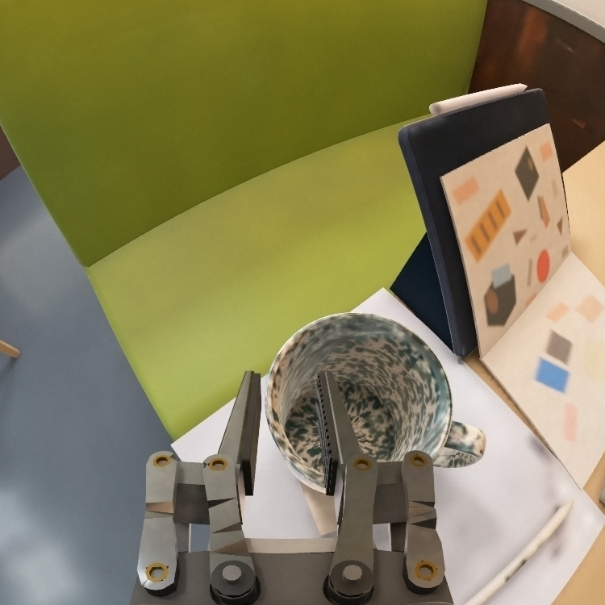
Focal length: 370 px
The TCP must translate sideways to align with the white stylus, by 6 in to the right.
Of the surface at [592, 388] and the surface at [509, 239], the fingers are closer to the surface at [509, 239].
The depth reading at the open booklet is 11 in.
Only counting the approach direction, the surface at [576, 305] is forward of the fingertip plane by 5 in.
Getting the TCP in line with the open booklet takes 9 in to the right and 0 in up.
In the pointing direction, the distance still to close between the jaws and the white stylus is 5 in.
